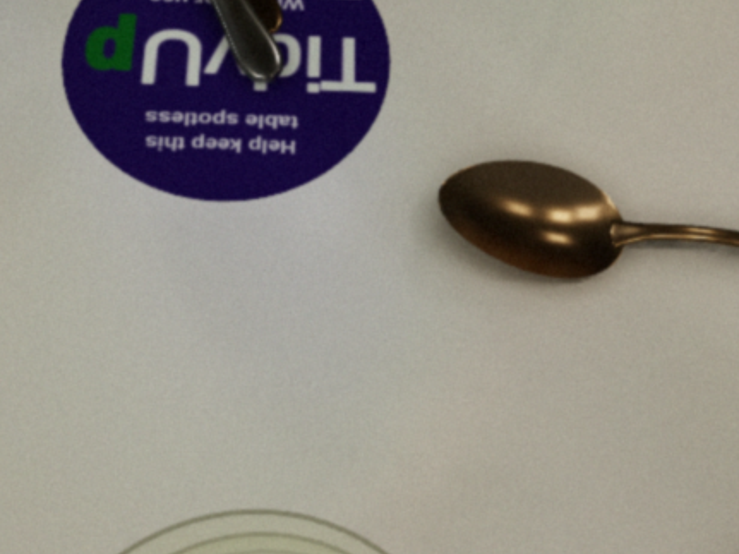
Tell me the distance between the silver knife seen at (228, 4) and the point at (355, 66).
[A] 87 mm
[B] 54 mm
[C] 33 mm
B
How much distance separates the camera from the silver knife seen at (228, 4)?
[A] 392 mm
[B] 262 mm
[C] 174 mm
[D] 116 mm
A
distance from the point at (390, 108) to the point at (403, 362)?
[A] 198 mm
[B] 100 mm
B
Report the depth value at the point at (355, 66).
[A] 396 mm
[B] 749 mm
A
